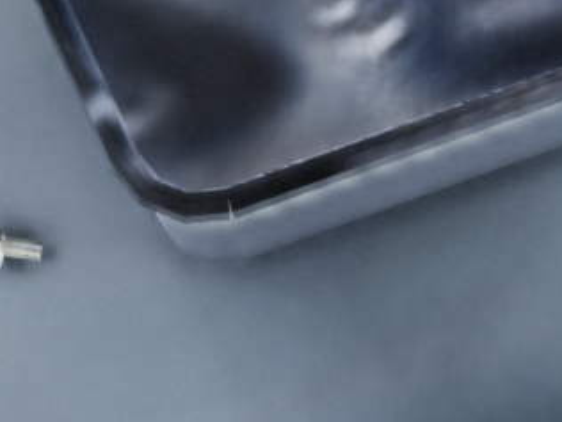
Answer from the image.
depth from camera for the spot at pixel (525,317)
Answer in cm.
26.1 centimetres

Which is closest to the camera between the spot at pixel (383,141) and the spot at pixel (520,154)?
the spot at pixel (383,141)

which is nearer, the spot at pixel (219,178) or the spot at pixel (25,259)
the spot at pixel (219,178)

